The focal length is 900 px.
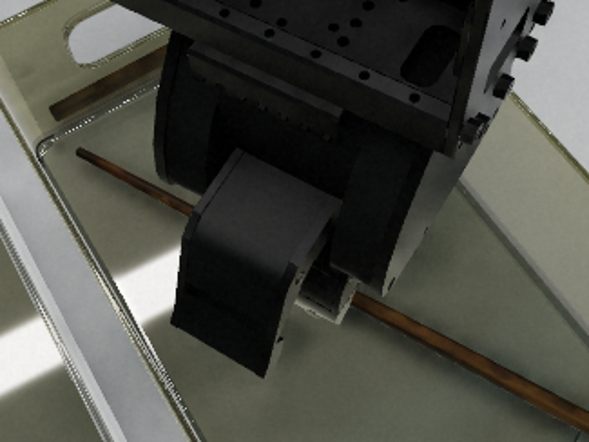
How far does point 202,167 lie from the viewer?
0.24m

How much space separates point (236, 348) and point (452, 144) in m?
0.09

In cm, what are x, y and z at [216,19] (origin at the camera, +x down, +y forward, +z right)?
(-4.6, 20.5, -1.8)

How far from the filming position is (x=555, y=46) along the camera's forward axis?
420mm

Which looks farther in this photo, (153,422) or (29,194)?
(29,194)

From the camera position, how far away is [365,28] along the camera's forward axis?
0.21m

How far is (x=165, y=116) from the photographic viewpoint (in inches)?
9.26

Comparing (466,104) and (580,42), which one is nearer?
(466,104)

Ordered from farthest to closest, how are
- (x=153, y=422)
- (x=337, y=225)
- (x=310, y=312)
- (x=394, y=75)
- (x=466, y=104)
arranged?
(x=153, y=422)
(x=310, y=312)
(x=337, y=225)
(x=394, y=75)
(x=466, y=104)

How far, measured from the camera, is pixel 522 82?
411 mm

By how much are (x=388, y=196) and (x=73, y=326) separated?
7.62 inches

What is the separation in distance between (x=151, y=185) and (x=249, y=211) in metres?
0.16

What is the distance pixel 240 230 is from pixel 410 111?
0.203 ft

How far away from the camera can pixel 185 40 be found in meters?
0.23

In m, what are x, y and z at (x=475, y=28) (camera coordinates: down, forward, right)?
(-0.034, 0.163, 0.032)

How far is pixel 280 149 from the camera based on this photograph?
230mm

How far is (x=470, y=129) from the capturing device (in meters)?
0.19

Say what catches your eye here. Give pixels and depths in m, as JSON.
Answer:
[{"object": "brown wooden chopstick", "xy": [582, 421], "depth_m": 0.328}]
